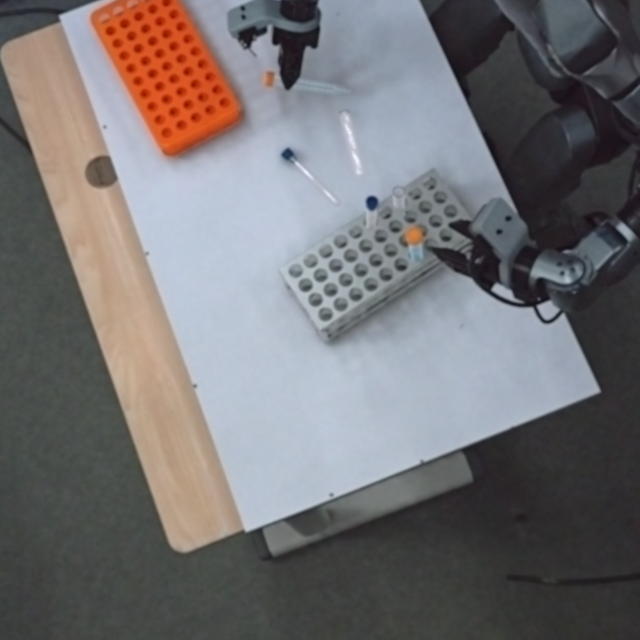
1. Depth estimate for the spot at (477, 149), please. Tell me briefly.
That's 5.5 feet.
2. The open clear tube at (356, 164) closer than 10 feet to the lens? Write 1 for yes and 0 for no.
1
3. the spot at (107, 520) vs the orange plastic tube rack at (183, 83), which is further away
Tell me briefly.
It would be the spot at (107, 520).
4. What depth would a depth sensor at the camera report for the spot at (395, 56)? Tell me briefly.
The camera is 5.7 feet from the spot at (395, 56).
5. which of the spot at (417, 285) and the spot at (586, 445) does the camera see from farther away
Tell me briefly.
The spot at (586, 445) is farther.
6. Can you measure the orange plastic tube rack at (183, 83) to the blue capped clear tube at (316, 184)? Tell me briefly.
Roughly 0.8 feet.
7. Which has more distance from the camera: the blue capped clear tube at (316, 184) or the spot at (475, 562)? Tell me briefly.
The spot at (475, 562) is more distant.
